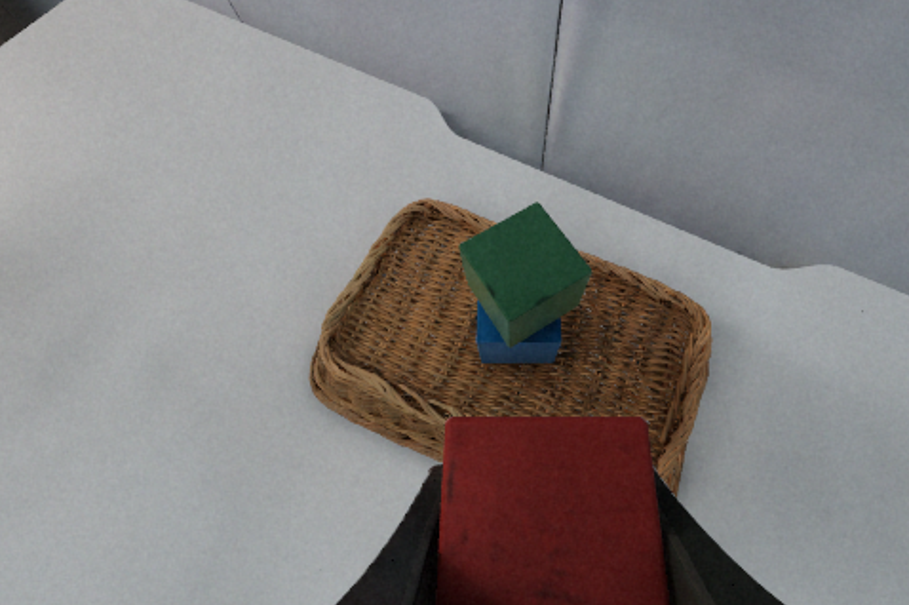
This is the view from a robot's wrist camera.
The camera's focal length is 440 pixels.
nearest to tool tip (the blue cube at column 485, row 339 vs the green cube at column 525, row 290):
The green cube.
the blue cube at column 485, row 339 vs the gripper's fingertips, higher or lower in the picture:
Higher.
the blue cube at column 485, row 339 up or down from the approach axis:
Down.
